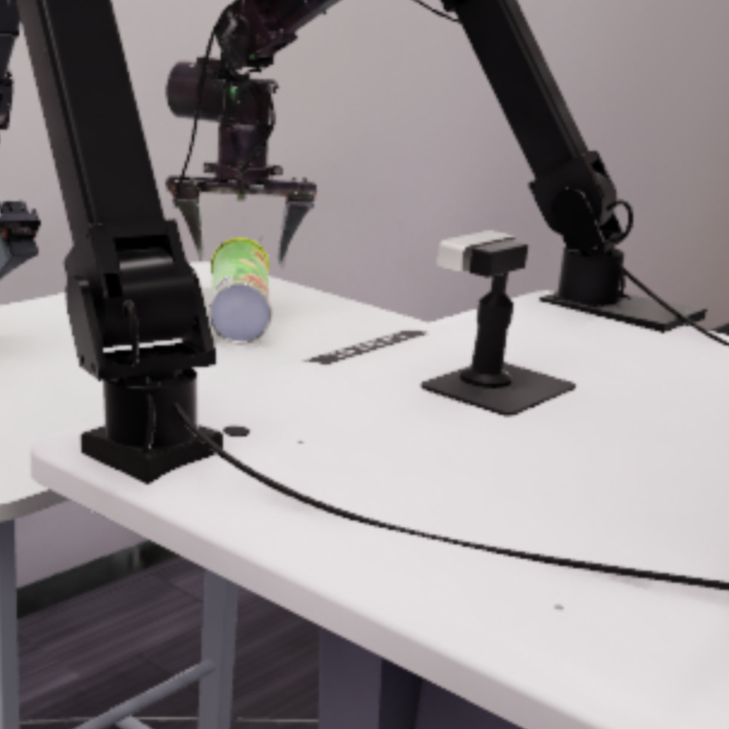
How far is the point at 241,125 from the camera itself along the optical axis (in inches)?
52.26

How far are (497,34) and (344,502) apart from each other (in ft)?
2.073

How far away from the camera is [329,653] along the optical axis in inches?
33.94

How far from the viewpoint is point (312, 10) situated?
1.273m

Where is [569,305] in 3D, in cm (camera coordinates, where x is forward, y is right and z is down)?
(121.4, 20.4, -5.7)

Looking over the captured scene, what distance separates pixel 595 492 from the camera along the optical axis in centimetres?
77.3

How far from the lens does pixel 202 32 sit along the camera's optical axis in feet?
6.335

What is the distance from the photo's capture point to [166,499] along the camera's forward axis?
28.14 inches

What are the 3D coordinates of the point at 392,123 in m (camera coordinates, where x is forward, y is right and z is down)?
(2.364, 0.051, -0.466)

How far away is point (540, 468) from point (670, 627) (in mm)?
204

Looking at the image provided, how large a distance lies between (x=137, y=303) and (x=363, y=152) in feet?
5.365

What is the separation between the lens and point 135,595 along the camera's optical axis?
2045 mm

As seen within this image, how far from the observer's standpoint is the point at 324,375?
94.7cm

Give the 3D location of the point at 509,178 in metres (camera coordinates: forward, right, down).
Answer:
(2.742, 0.323, -0.414)

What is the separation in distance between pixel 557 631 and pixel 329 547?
138 mm

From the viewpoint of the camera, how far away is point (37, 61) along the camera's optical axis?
0.785m
